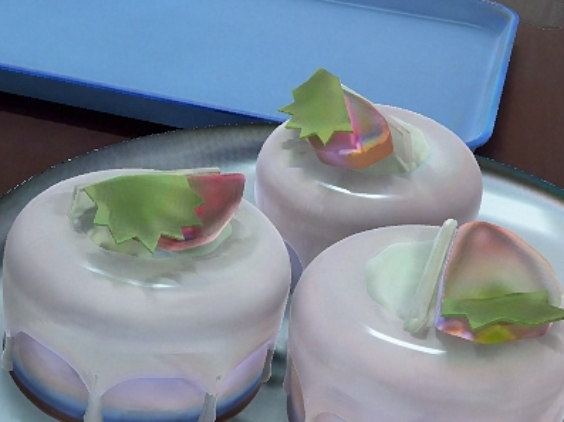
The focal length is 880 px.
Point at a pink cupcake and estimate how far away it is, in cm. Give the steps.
Location: (127, 273)
Edge pixels: (2, 304), (286, 304)
Size in pixels = 286 − 2 = 284 px
True size ≈ 6.3 cm
Distance = focal length × true size ÷ size in pixels = 880 × 6.3 ÷ 284 = 19.5 cm
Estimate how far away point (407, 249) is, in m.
0.21
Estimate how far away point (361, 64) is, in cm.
43.8
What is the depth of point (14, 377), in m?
0.20
